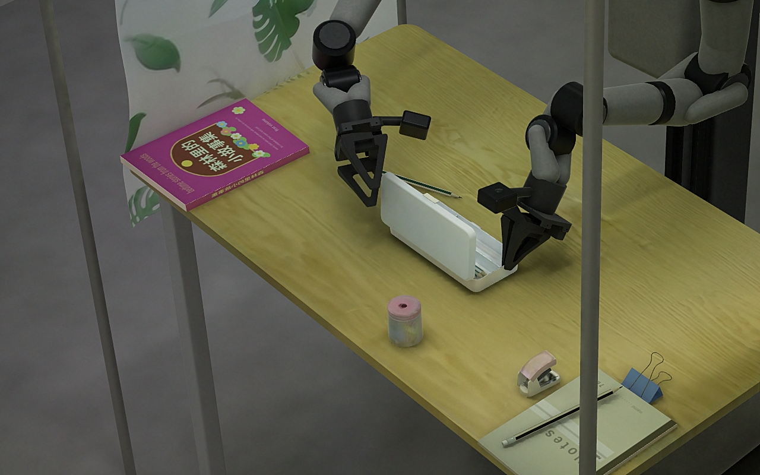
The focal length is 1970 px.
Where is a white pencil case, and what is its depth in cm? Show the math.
Pixel: (409, 213)
Opposite edges: (381, 191), (503, 278)
Size in the image = √((503 - 381)² + (278 - 191)²) = 150 px
Real size ≈ 22.3 cm
Distance from the camera = focal length · real size / size in the image = 1970 · 22.3 / 150 = 292.9 cm
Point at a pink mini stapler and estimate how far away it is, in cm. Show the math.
Pixel: (542, 373)
Opposite edges: (517, 384), (556, 364)
Size in the image = √((556 - 517)² + (384 - 364)²) = 44 px
Real size ≈ 6.0 cm
Distance from the camera = focal length · real size / size in the image = 1970 · 6.0 / 44 = 268.6 cm
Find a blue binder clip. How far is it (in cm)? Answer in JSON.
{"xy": [633, 380], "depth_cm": 263.6}
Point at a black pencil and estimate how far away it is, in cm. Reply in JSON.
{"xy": [558, 416], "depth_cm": 258.1}
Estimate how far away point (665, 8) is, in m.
2.980
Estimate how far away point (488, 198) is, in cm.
272.9
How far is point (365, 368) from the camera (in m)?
3.824
